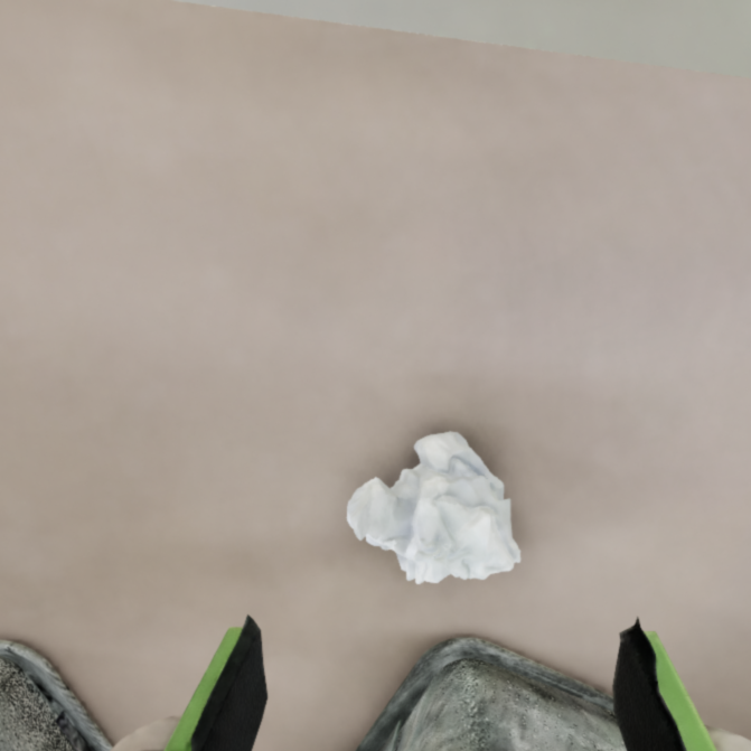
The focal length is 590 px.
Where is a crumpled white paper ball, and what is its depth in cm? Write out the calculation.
Pixel: (425, 525)
Opposite edges: (400, 474), (484, 578)
Apparent size = √((484 − 400)² + (578 − 474)²) = 134 px
Actual size ≈ 4.8 cm
Distance from the camera = focal length × actual size ÷ apparent size = 590 × 4.8 ÷ 134 = 21.1 cm
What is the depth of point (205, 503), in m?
0.245
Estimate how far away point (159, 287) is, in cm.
21.5
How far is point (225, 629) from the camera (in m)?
0.267
